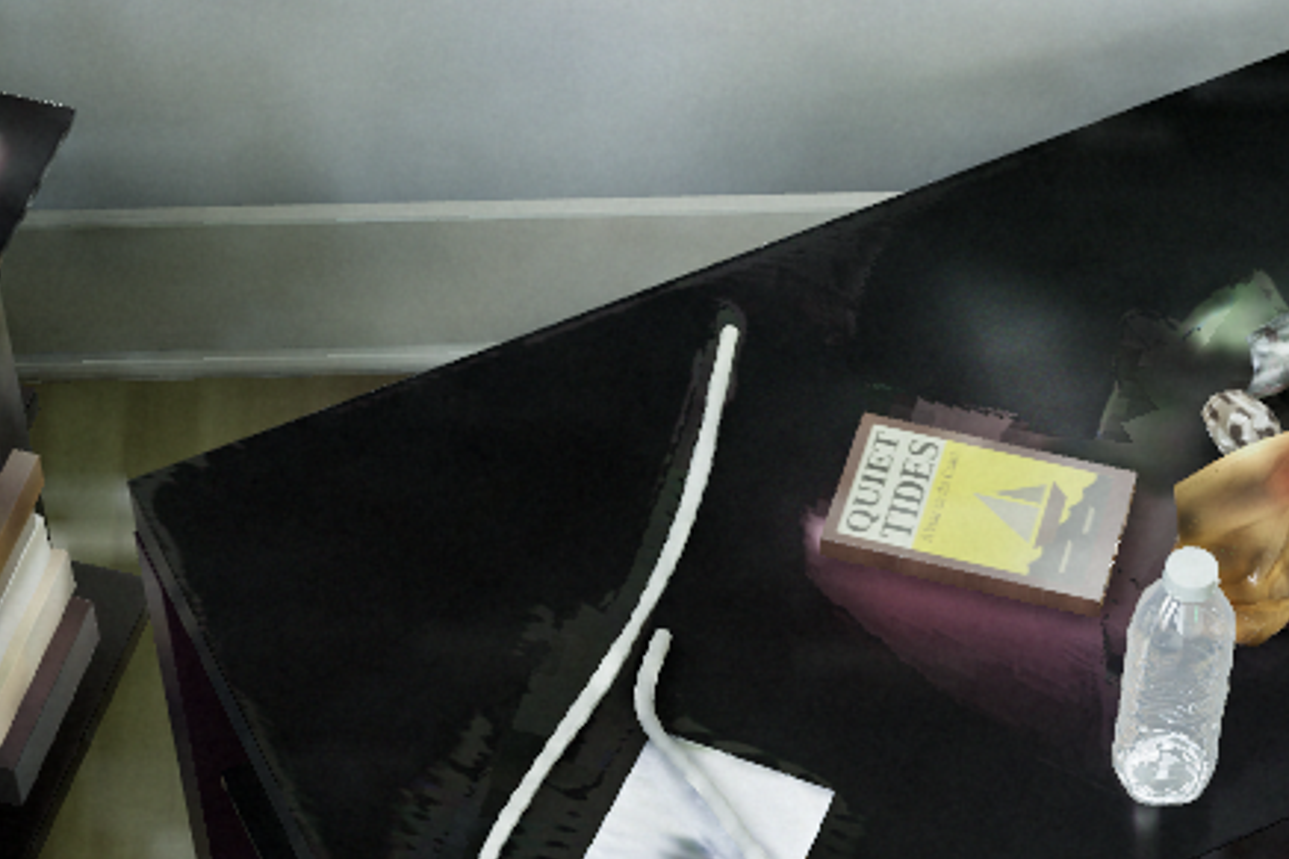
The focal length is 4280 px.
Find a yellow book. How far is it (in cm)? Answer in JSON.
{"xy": [904, 470], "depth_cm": 268.7}
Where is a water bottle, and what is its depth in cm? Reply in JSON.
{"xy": [1163, 712], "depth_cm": 247.7}
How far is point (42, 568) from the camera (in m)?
3.008
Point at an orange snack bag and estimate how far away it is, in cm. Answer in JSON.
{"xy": [1266, 571], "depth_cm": 260.3}
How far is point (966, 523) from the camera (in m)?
2.661
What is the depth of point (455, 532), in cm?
266.7
